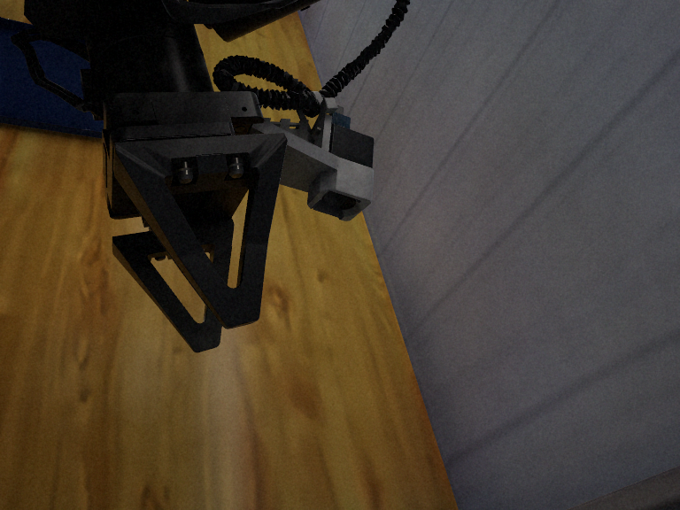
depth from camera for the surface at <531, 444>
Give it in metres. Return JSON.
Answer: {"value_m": 0.366}
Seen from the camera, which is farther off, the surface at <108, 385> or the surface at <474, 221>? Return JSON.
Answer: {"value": "surface at <474, 221>"}
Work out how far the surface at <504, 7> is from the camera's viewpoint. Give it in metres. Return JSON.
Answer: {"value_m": 0.448}
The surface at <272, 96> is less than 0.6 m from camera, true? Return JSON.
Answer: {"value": true}
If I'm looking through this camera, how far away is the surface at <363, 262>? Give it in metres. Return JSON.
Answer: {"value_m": 0.592}
